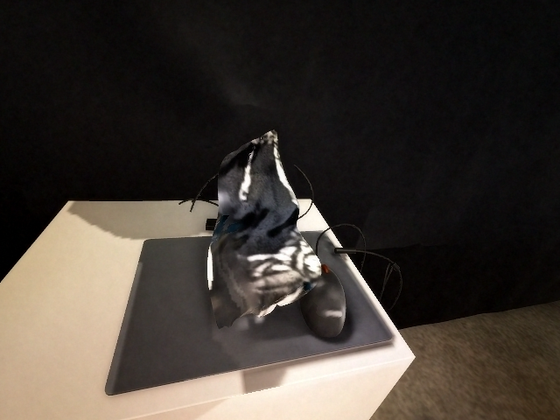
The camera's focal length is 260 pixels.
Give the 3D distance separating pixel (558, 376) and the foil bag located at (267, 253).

142.7 cm.

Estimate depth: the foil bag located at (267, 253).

35.0 cm.

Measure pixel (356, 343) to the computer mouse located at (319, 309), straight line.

5.9 cm.

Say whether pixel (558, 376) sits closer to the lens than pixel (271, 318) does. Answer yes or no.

No.

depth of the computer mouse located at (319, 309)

31.0 cm.

